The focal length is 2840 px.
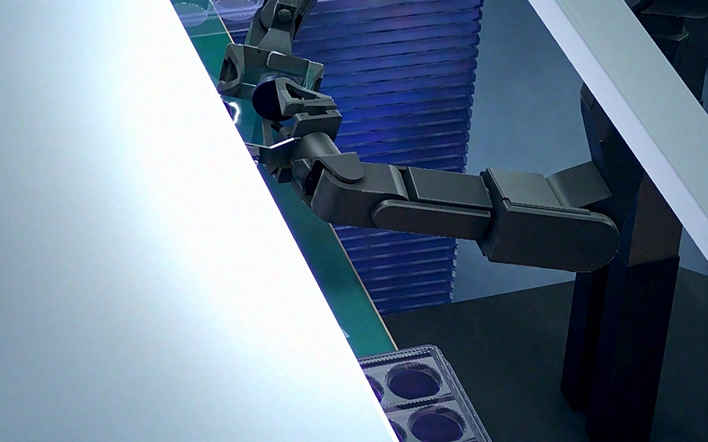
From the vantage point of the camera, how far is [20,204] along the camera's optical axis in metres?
2.910

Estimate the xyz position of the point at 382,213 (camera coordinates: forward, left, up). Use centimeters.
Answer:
(344.1, -3.4, 1.0)

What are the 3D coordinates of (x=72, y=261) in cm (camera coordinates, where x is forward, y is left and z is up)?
(284.4, 28.1, -4.0)

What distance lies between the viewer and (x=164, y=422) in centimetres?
266.7

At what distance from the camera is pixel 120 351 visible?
2.741 metres

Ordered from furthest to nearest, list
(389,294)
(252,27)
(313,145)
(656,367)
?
1. (389,294)
2. (656,367)
3. (252,27)
4. (313,145)

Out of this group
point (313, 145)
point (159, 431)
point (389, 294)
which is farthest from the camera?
point (389, 294)

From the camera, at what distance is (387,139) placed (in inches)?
171.18

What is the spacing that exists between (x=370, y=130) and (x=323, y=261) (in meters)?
0.746

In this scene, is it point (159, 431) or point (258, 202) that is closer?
point (159, 431)

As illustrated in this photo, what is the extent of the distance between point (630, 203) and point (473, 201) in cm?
20.2

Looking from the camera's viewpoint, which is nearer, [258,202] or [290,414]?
[290,414]

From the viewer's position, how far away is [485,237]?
3506 mm

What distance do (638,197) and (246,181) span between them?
976 mm

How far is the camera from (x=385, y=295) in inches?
179.14

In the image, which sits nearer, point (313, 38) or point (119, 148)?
point (119, 148)

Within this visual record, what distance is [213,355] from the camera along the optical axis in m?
2.745

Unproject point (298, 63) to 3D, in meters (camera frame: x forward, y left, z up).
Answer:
(3.661, 0.072, 0.203)

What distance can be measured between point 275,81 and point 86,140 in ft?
1.898

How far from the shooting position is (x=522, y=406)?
4164 millimetres

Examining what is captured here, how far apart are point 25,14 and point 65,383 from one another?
2.030 feet

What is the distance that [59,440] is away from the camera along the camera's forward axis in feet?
8.656

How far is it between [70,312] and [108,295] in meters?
0.045
